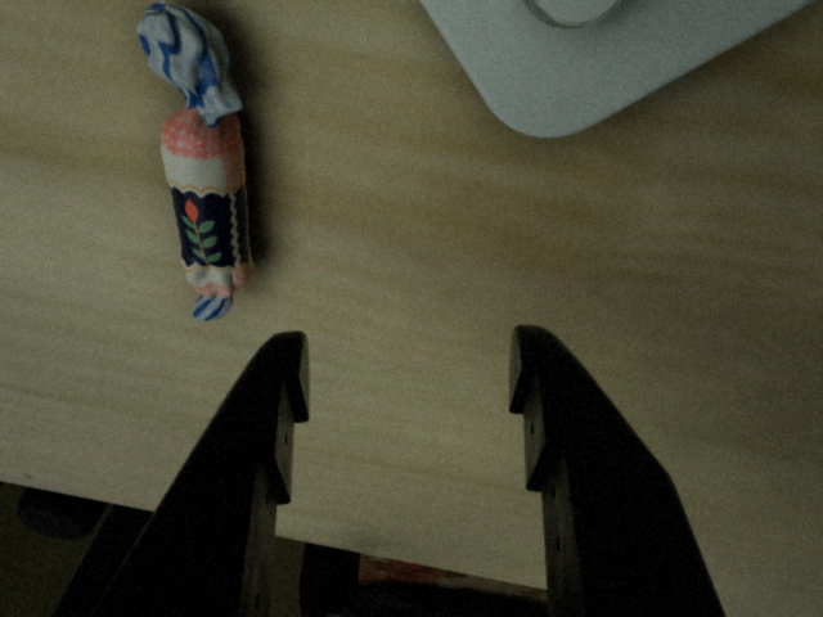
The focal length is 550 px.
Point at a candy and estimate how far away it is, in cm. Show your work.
Location: (216, 274)
Opposite edges: (179, 6), (235, 292)
Size in pixels = √((235 − 179)² + (292 − 6)²) = 291 px
Physical size ≈ 5.2 cm
Depth = focal length × physical size / size in pixels = 550 × 5.2 / 291 = 9.8 cm
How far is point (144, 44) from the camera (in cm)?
8.5
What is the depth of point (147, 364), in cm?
15.1
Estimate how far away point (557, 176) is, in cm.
10.0
